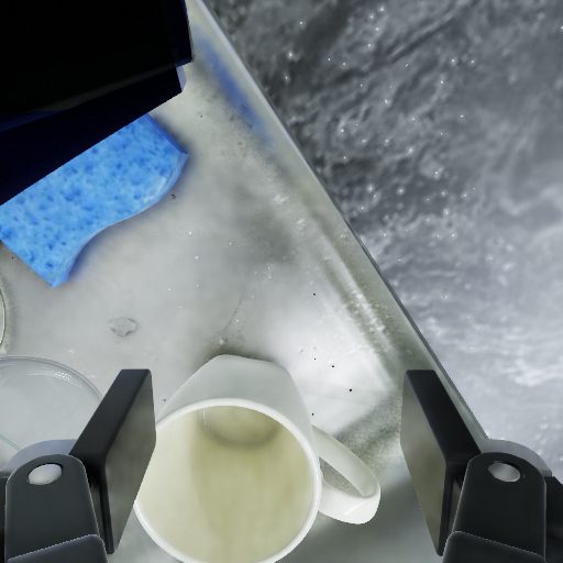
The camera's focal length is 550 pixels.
Q: Distance of the cream mug at [213, 508] from the lens?
A: 12.2 inches
Q: Compute the depth of pixel [139, 533] in camera coordinates.
A: 15.4 inches
Q: From the camera's point of view, is pixel [59, 202] or pixel [37, 490] farther away?
A: pixel [59, 202]
Q: Pixel [308, 13] closer than 20 inches to the lens?
A: yes
Q: Please verify whether the lens is less than 4 inches from pixel [514, 324].
A: no
Q: Find the distance between pixel [90, 463] and the camera.
A: 3.8 inches
Q: Please report the distance between the lens and pixel [179, 198].
A: 13.5 inches
Q: I'm wondering how far pixel [179, 198] is from the cream mug at [213, 508].
A: 7.3 inches
